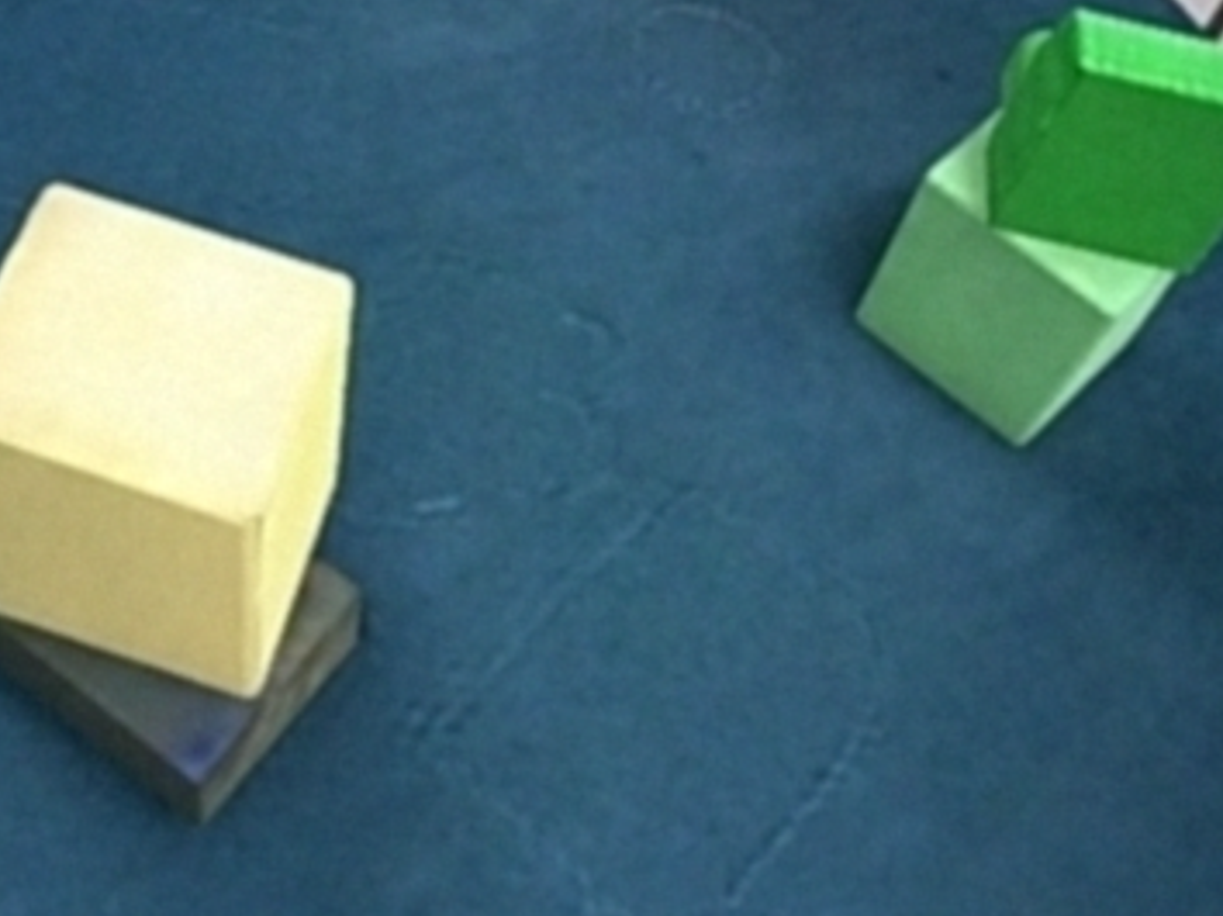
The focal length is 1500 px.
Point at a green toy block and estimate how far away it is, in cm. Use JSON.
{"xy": [1169, 126], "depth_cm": 39.8}
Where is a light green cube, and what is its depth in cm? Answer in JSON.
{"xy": [969, 333], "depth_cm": 46.9}
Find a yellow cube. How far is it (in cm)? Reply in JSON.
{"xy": [150, 534], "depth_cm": 30.5}
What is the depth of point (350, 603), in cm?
37.8
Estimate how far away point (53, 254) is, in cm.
31.7
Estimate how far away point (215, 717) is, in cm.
35.4
